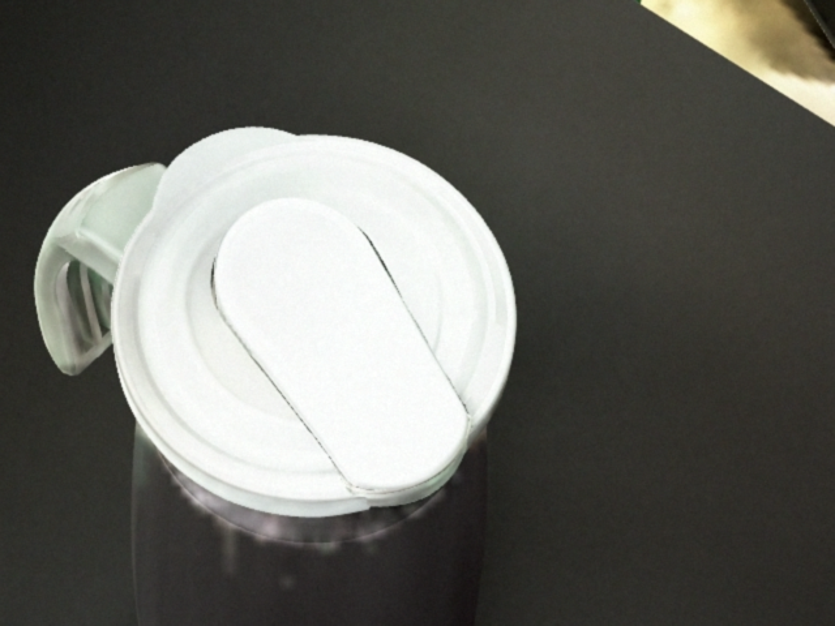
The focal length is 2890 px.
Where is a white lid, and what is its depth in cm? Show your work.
Pixel: (347, 318)
Opposite edges: (112, 302), (514, 349)
Apparent size = √((514 - 112)² + (349 - 302)²) = 405 px
True size ≈ 8.7 cm
Depth = focal length · true size / apparent size = 2890 · 8.7 / 405 = 62.1 cm
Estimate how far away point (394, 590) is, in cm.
67.8
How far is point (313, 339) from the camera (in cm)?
61.6
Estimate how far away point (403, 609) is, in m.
0.691
